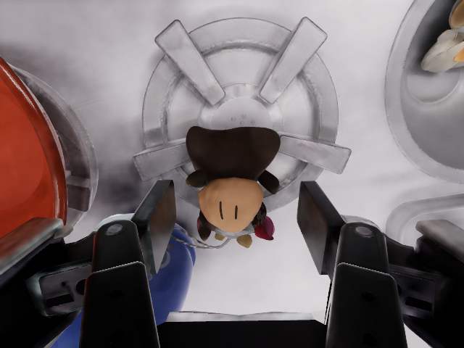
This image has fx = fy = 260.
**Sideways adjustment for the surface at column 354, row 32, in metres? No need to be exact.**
Maybe 0.08 m right.

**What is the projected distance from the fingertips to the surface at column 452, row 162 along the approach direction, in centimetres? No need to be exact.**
9 cm.

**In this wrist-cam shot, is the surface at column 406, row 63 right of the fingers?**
yes

